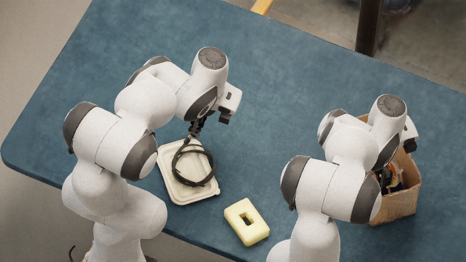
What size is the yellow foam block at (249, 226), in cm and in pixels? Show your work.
Real span ≈ 11.7 cm
Endpoints: (233, 204), (260, 241)
Apparent span = sqrt((260 - 233)^2 + (241 - 204)^2) = 46 px
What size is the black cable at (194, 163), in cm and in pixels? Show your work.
Real span ≈ 11.8 cm
Endpoints: (181, 183), (206, 147)
Apparent span = sqrt((206 - 181)^2 + (183 - 147)^2) = 44 px
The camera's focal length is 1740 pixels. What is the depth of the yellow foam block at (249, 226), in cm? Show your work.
Distance = focal length * real span / apparent span = 1740 * 11.7 / 46 = 442.6 cm
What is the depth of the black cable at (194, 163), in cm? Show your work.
Distance = focal length * real span / apparent span = 1740 * 11.8 / 44 = 466.6 cm
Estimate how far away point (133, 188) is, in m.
4.02
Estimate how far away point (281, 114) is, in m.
4.59
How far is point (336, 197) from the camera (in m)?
3.65
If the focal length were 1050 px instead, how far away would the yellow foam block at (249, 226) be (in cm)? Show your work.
Distance = focal length * real span / apparent span = 1050 * 11.7 / 46 = 267.1 cm
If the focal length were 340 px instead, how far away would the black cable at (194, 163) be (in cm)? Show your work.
Distance = focal length * real span / apparent span = 340 * 11.8 / 44 = 91.2 cm
